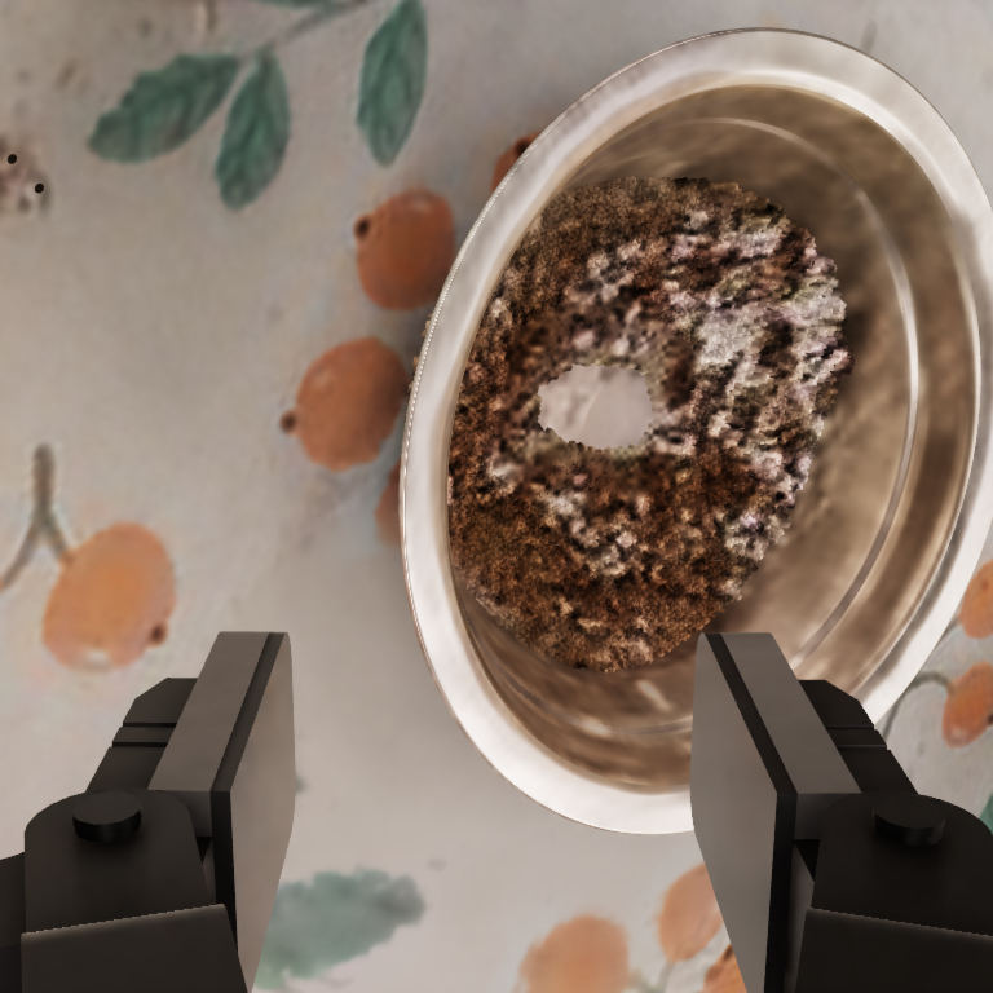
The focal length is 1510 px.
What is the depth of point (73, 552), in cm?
23.9
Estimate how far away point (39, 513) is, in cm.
23.5
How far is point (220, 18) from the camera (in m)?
0.233
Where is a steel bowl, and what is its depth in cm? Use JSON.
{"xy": [905, 547], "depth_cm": 28.9}
